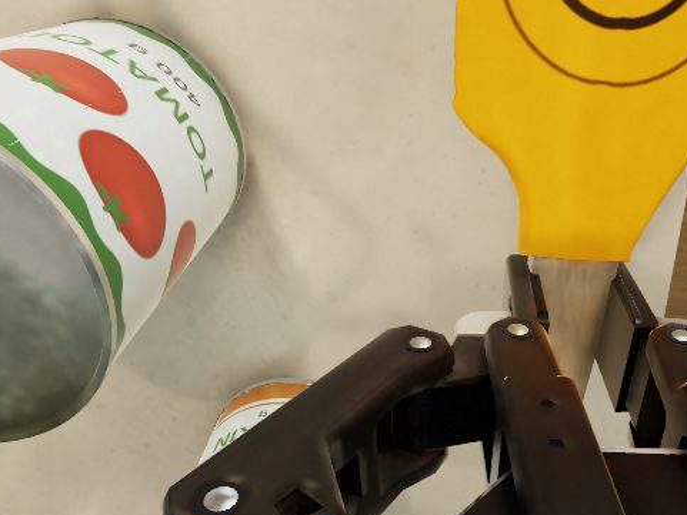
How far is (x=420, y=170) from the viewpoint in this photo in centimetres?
23.7

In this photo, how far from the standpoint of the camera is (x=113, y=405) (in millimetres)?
297

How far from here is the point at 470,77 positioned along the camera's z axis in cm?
13.8

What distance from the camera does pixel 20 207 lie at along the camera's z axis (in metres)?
0.14

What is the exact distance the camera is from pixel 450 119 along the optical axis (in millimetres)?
228

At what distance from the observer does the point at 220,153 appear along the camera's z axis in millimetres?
217

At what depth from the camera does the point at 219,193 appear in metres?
0.21

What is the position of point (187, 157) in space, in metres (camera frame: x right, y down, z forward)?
(-0.040, -0.025, 0.192)

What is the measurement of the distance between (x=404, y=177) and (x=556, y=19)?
0.11m

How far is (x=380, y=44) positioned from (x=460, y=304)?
96 mm

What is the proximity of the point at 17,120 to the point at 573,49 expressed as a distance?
0.11 meters

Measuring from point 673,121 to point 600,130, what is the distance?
0.01 m

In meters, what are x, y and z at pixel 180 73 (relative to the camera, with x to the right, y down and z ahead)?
(-0.045, -0.052, 0.215)

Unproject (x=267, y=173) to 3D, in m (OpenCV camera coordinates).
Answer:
(-0.024, -0.028, 0.245)

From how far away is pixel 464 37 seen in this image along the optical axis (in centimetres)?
13.6

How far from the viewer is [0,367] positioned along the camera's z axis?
153 millimetres
